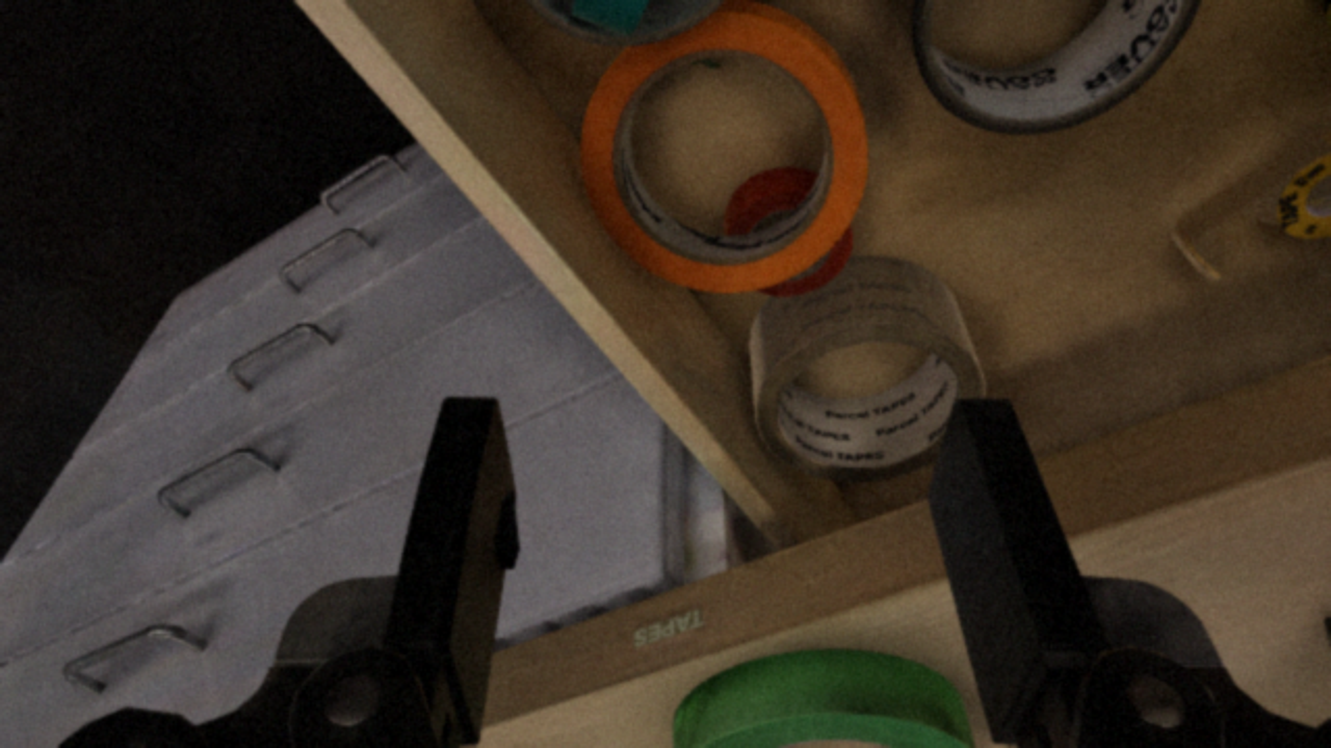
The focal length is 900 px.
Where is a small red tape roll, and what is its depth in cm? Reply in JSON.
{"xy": [785, 181], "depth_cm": 36.0}
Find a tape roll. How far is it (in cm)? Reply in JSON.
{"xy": [864, 439], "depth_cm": 43.5}
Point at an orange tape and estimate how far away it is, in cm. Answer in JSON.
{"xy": [770, 30], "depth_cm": 30.3}
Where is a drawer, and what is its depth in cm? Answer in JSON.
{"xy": [398, 300], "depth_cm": 74.5}
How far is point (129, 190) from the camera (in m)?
1.209
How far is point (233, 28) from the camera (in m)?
1.061
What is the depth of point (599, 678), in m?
0.358
